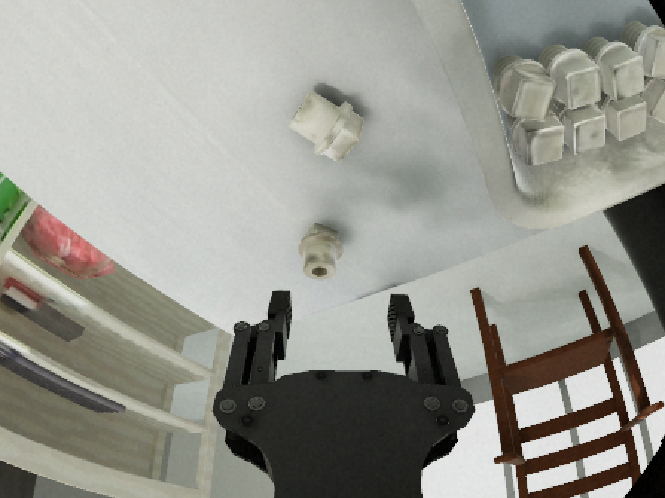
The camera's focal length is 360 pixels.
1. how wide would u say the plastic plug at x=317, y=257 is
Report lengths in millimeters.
25 millimetres
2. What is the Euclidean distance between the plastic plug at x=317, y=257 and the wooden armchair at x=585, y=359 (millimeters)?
1422 millimetres
